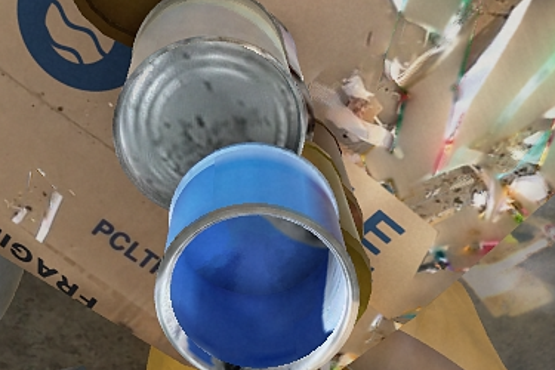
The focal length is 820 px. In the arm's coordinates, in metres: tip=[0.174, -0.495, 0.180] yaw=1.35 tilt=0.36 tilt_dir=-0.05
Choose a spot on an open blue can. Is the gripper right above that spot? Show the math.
Open blue can: pixel (240, 314)
Going straight down, the gripper lands at: (253, 197)
Gap right in the picture ≈ -0.006 m
Gap up in the picture ≈ -0.042 m
Picture right, in the arm's axes = (cos(yaw), sin(yaw)) = (cos(1.35), sin(1.35)) = (0.219, 0.976)
Picture up, in the arm's axes = (-sin(yaw), cos(yaw)) = (-0.976, 0.219)
Move = gap right × picture right + gap up × picture up = -0.006 × (0.219, 0.976) + (-0.042) × (-0.976, 0.219) = (0.040, -0.015) m
Goal = tip + move = (0.174, -0.495) + (0.040, -0.015) = (0.214, -0.510) m
Distance to move = √(0.040² + (-0.015)²) = 0.043 m
Lined up (within 0.02 m)? 0.043 ≥ 0.02, so no
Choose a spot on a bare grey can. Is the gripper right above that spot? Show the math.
Bare grey can: pixel (191, 92)
Going straight down, the gripper lands at: (253, 197)
Gap right in the picture ≈ -0.025 m
Gap up in the picture ≈ 0.042 m
Picture right, in the arm's axes = (cos(yaw), sin(yaw)) = (cos(1.35), sin(1.35)) = (0.219, 0.976)
Picture up, in the arm's axes = (-sin(yaw), cos(yaw)) = (-0.976, 0.219)
Move = gap right × picture right + gap up × picture up = -0.025 × (0.219, 0.976) + 0.042 × (-0.976, 0.219) = (-0.046, -0.015) m
Goal = tip + move = (0.174, -0.495) + (-0.046, -0.015) = (0.128, -0.510) m
Distance to move = √((-0.046)² + (-0.015)²) = 0.048 m
Lined up (within 0.02 m)? 0.048 ≥ 0.02, so no
